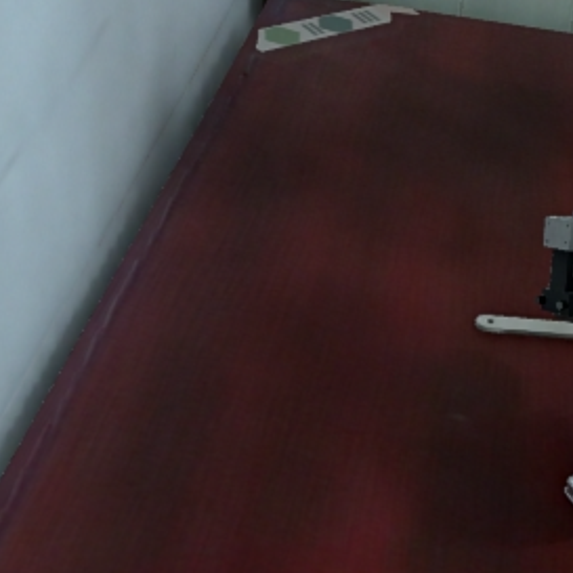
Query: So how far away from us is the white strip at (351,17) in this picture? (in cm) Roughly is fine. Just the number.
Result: 102
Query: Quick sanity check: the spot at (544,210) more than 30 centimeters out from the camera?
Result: Yes
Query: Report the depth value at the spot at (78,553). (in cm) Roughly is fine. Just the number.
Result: 56
